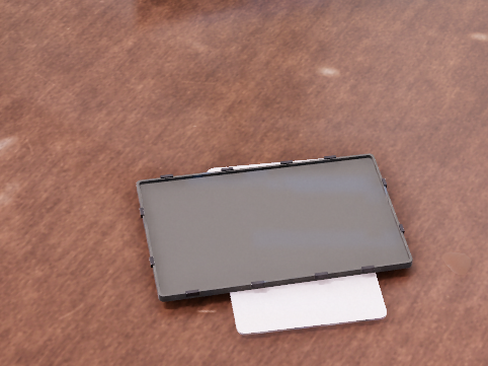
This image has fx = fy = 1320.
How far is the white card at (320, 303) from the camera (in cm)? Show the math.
Real span ≈ 5.5 cm
Edge pixels: (233, 316), (381, 295)
Span in the image = √((381 − 233)² + (316 − 295)²) = 149 px
Depth = focal length × real span / span in the image = 1320 × 5.5 / 149 = 48.7 cm
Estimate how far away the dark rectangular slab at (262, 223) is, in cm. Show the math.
Real span ≈ 9.7 cm
Edge pixels: (146, 240), (392, 206)
Span in the image = √((392 − 146)² + (240 − 206)²) = 248 px
Depth = focal length × real span / span in the image = 1320 × 9.7 / 248 = 51.6 cm
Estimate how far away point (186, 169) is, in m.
0.532
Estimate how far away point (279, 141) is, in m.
0.548
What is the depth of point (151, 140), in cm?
54.2
